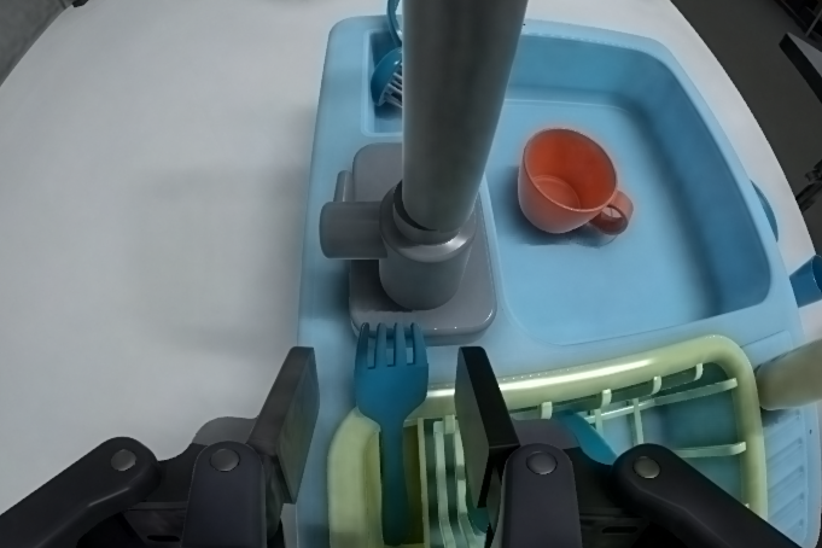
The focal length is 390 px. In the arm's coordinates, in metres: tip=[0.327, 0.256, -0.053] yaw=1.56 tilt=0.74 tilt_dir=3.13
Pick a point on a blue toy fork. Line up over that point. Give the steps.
Blue toy fork: pixel (398, 398)
Spot straight below the gripper: (388, 381)
Offset right in the image ≈ 0.003 m
Offset up in the image ≈ -0.006 m
Image right, in the arm's axes = (cos(yaw), sin(yaw)) = (cos(1.56), sin(1.56)) = (0.011, 1.000)
Image up, in the arm's axes = (-sin(yaw), cos(yaw)) = (-1.000, 0.011)
Move = offset right × image right + offset up × image up = 0.003 × (0.011, 1.000) + (-0.006) × (-1.000, 0.011) = (0.006, 0.003) m
New position = tip + move = (0.327, 0.256) + (0.006, 0.003) = (0.333, 0.259) m
Distance to move = √(0.006² + 0.003²) = 0.007 m
Lined up before moving (within 0.02 m)? 0.007 < 0.02, so yes
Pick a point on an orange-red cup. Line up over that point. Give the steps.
Orange-red cup: pixel (587, 175)
Spot straight below the gripper: (388, 381)
Offset right in the image ≈ 0.124 m
Offset up in the image ≈ 0.123 m
Image right, in the arm's axes = (cos(yaw), sin(yaw)) = (cos(1.56), sin(1.56)) = (0.011, 1.000)
Image up, in the arm's axes = (-sin(yaw), cos(yaw)) = (-1.000, 0.011)
Move = offset right × image right + offset up × image up = 0.124 × (0.011, 1.000) + 0.123 × (-1.000, 0.011) = (-0.122, 0.125) m
New position = tip + move = (0.327, 0.256) + (-0.122, 0.125) = (0.205, 0.381) m
Distance to move = √((-0.122)² + 0.125²) = 0.175 m
Lined up before moving (within 0.02 m)? 0.175 ≥ 0.02, so no
